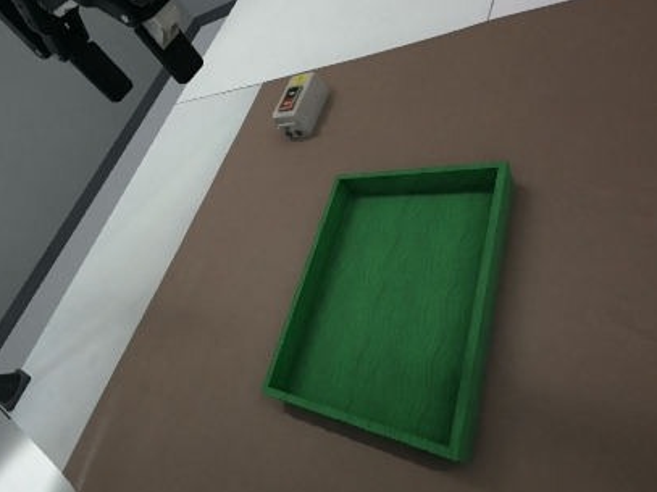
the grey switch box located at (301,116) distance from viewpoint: 66.8 cm
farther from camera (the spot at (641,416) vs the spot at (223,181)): The spot at (223,181)
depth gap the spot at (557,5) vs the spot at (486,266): 15.2 cm
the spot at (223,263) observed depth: 64.3 cm
